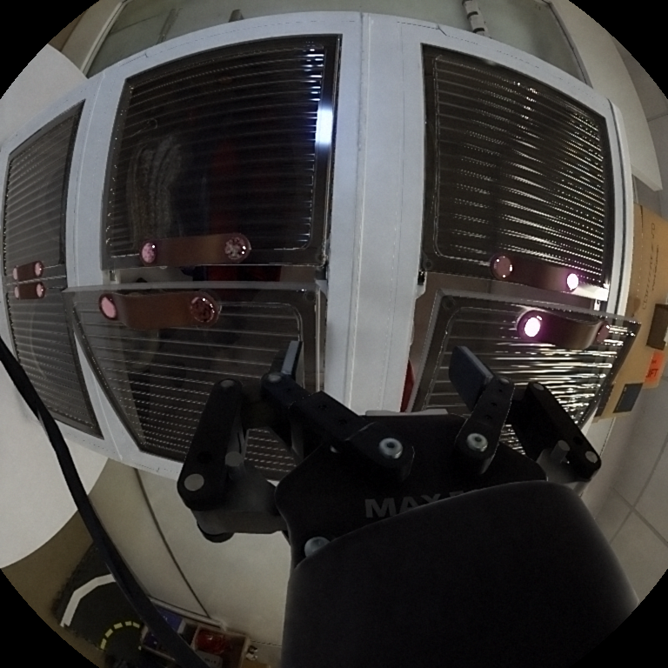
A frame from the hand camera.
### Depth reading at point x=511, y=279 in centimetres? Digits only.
17.6

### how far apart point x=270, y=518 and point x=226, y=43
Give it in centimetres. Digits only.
30.1

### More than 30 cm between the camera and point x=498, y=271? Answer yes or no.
No.

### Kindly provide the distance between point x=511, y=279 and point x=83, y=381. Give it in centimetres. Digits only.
41.9

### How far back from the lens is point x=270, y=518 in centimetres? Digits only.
6.2

